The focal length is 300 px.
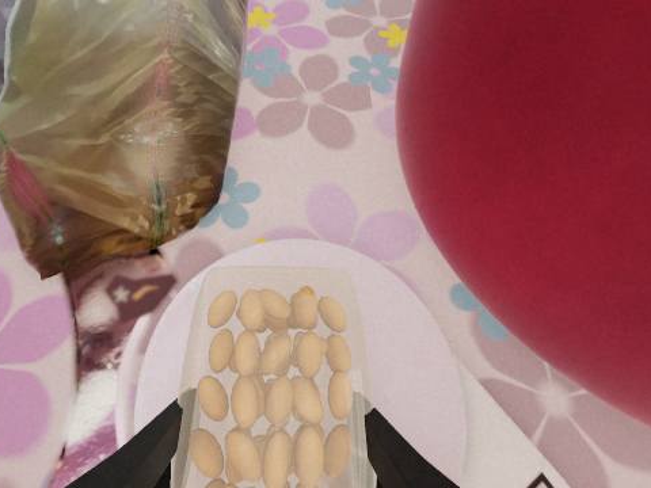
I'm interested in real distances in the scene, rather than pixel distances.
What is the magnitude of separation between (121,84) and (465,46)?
138mm

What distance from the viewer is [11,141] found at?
122 millimetres

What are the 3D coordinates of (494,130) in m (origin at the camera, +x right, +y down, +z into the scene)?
(0.051, -0.036, 0.103)

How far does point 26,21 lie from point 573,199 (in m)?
0.205

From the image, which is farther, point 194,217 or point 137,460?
point 194,217

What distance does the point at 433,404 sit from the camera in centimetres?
13.7

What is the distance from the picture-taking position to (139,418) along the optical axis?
0.373 ft

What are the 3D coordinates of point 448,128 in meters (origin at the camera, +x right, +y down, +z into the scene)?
(0.045, -0.045, 0.124)

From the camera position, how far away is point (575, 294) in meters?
0.107

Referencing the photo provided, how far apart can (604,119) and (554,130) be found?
0.011m

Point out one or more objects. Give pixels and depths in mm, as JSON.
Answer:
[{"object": "crumpled plastic bag", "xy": [95, 126], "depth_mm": 127}]

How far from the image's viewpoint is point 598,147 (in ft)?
0.260

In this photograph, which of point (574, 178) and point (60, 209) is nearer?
point (574, 178)

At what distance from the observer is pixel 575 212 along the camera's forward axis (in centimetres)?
9.2

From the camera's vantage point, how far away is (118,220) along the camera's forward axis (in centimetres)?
14.2

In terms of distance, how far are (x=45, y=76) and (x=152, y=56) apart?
54 mm

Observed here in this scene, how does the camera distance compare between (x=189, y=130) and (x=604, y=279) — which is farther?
(x=189, y=130)

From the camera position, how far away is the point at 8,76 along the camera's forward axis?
12.1 centimetres
